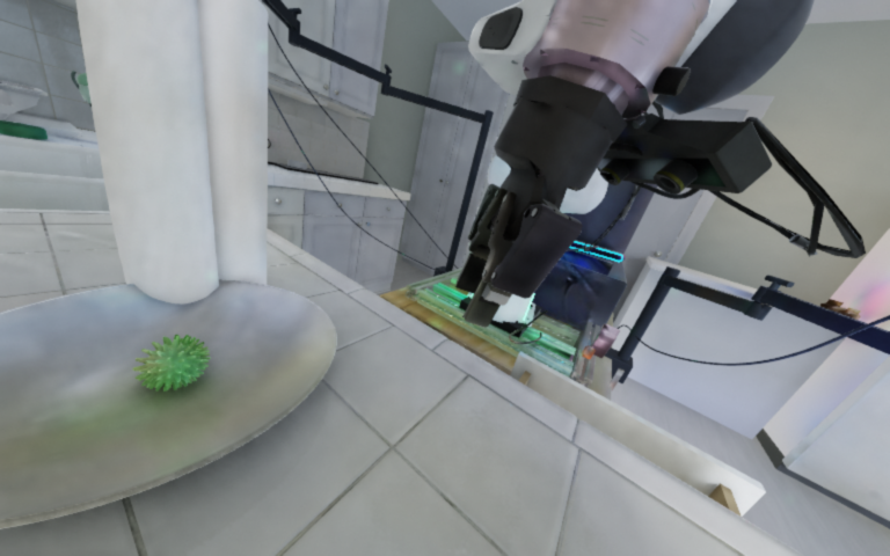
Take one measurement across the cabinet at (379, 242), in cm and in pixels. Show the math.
Actual span: about 60.0 cm
Edge pixels: (374, 286), (383, 217)
Apparent span = sqrt((383 - 374)^2 + (286 - 217)^2) = 70 px
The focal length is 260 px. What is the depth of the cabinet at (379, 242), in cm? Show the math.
Distance = focal length * actual span / apparent span = 260 * 60.0 / 70 = 222.9 cm
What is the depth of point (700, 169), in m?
0.162
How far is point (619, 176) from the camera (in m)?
0.225
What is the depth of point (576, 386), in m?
0.424
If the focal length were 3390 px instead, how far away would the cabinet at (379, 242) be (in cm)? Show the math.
Distance = focal length * actual span / apparent span = 3390 * 60.0 / 70 = 2905.7 cm
